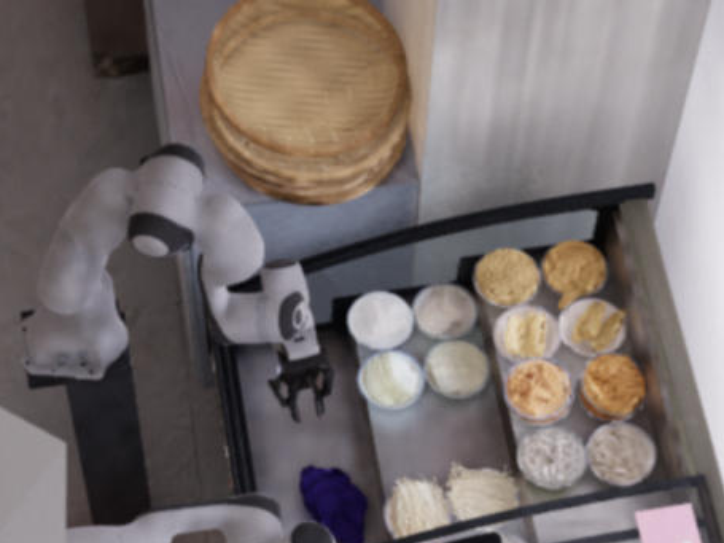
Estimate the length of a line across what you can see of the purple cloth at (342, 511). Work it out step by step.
Actual span ≈ 19.0 cm
Edge pixels: (306, 468), (364, 537)
Apparent span = sqrt((364 - 306)^2 + (537 - 468)^2) = 90 px
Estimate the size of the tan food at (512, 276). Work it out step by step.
Actual span ≈ 12.8 cm
Edge pixels: (475, 276), (537, 276)
Apparent span = 537 - 475 = 62 px
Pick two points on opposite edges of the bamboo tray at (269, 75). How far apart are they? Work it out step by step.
Actual span ≈ 42.9 cm
Edge pixels: (207, 78), (407, 78)
Apparent span = 407 - 207 = 200 px
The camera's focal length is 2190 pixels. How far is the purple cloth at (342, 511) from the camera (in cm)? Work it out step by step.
Depth = focal length * actual span / apparent span = 2190 * 19.0 / 90 = 462.3 cm
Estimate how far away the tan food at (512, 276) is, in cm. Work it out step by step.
Depth = focal length * actual span / apparent span = 2190 * 12.8 / 62 = 452.1 cm
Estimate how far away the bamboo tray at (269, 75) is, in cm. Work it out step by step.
Depth = focal length * actual span / apparent span = 2190 * 42.9 / 200 = 469.8 cm
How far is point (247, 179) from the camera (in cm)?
470.9
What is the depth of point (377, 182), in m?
4.74
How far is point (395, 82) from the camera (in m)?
4.71
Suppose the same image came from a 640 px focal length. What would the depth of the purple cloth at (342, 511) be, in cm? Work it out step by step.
Depth = focal length * actual span / apparent span = 640 * 19.0 / 90 = 135.1 cm
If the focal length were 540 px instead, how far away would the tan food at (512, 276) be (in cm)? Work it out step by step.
Depth = focal length * actual span / apparent span = 540 * 12.8 / 62 = 111.5 cm
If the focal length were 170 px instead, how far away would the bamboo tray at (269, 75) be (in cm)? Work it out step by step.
Depth = focal length * actual span / apparent span = 170 * 42.9 / 200 = 36.5 cm
